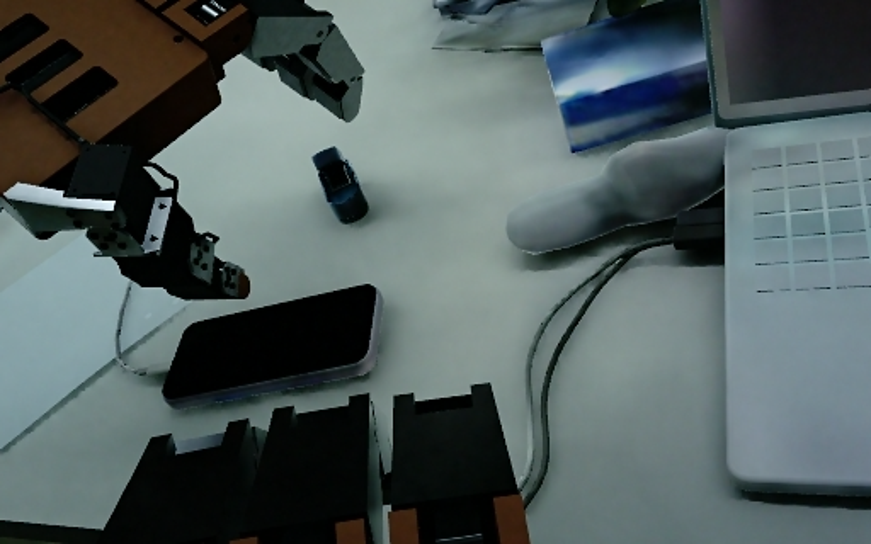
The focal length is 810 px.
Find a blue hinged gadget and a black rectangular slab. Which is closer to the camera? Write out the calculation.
Blue hinged gadget: pixel (337, 194), depth ≈ 65.6 cm
Black rectangular slab: pixel (220, 359), depth ≈ 54.9 cm
Depths: 54.9 < 65.6
Closer to the camera: black rectangular slab
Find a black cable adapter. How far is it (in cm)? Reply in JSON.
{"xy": [694, 232], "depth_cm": 47.9}
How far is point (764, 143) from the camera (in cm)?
49.2
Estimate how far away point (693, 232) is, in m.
0.48
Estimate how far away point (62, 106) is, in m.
0.42
